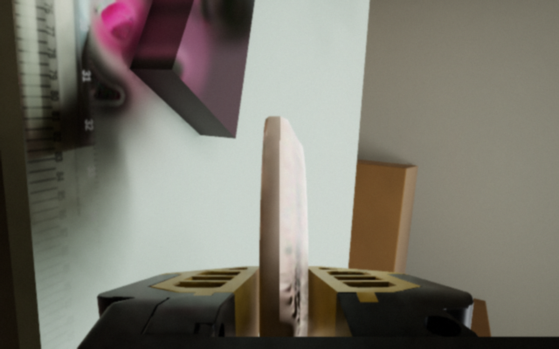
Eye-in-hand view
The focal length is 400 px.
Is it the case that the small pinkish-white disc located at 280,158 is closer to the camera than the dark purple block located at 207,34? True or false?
true
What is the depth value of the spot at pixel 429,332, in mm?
about 64 mm
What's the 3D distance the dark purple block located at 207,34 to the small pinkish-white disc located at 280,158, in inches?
about 5.9 in
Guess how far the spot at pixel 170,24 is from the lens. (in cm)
about 23.2 cm
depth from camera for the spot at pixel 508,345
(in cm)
about 5.4 cm
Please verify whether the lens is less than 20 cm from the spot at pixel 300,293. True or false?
true
